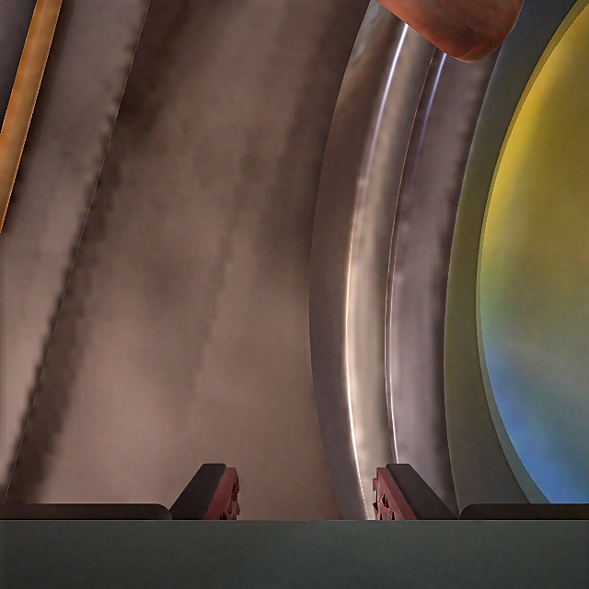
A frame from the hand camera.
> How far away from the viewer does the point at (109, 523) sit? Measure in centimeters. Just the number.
6.6
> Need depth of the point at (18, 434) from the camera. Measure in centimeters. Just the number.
24.9
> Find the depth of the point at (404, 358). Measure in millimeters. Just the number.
270
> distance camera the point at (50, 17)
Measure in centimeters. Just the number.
21.7
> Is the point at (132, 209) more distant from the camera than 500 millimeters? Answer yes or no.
no
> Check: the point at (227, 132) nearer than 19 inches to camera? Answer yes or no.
yes
